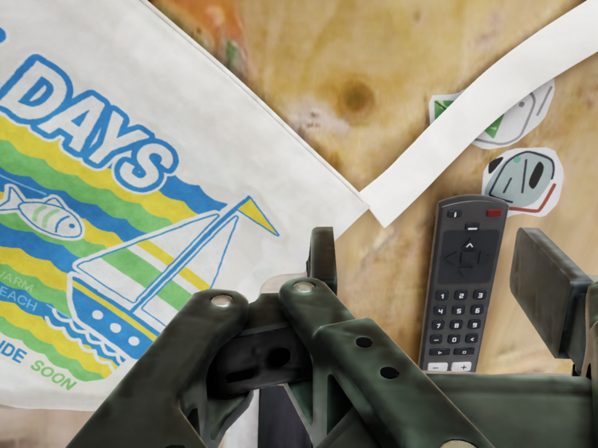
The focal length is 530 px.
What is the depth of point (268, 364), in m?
0.116
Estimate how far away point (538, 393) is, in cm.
8.8
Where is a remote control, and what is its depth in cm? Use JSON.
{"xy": [447, 305], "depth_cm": 31.1}
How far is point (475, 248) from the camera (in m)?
0.291
